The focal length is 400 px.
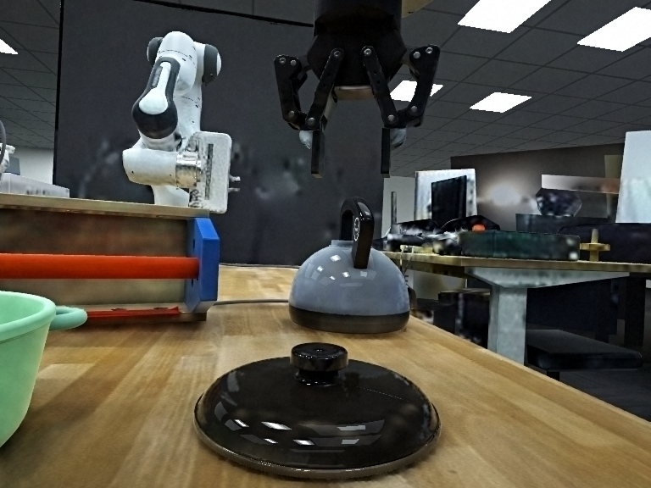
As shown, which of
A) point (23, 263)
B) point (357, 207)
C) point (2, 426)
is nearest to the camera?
point (2, 426)

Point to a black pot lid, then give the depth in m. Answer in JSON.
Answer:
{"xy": [308, 432], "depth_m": 0.155}

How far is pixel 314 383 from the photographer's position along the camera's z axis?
197mm

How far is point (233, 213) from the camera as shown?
6.985 feet

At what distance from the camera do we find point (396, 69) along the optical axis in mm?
339

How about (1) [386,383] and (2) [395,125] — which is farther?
(2) [395,125]

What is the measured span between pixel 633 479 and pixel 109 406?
23.8 centimetres

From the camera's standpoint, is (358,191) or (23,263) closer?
(23,263)

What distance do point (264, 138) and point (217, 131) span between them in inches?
9.75

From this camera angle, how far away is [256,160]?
7.082 ft

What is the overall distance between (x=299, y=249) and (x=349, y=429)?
2047mm

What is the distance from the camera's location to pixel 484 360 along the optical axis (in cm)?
32.0

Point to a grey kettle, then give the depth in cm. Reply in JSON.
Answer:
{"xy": [350, 303], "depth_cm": 38.9}

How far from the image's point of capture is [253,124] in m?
2.15

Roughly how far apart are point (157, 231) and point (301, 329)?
0.21m

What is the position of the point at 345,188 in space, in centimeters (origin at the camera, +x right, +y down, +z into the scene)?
(11.4, -31.7, 225.7)

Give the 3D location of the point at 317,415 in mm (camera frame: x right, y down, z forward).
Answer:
(-3, 72, 166)

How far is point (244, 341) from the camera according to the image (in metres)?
0.35

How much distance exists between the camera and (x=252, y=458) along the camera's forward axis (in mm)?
154
